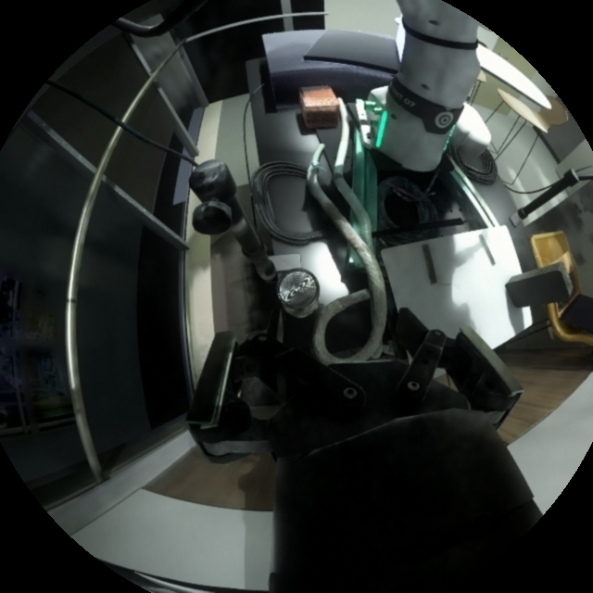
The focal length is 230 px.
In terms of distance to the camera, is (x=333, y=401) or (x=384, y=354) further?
(x=384, y=354)

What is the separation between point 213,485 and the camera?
0.417m

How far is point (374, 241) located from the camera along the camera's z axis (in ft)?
1.027

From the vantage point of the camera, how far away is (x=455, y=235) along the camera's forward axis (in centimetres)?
29.6

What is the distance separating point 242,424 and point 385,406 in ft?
0.171

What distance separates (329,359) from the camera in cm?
32.1

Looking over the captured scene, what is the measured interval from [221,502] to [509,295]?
0.721m

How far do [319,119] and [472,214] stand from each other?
37.3cm

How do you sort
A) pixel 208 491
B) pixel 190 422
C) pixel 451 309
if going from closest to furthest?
pixel 190 422 < pixel 451 309 < pixel 208 491

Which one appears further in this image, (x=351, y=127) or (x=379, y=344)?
(x=351, y=127)

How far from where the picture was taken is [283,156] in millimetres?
410

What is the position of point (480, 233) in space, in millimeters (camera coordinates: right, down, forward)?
(319, -108, 293)

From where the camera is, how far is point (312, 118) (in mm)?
377

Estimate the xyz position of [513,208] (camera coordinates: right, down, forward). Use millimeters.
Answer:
(555, -224, 359)

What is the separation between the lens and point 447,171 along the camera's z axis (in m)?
0.331

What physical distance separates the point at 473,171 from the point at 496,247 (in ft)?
0.744

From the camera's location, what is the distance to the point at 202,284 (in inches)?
54.26
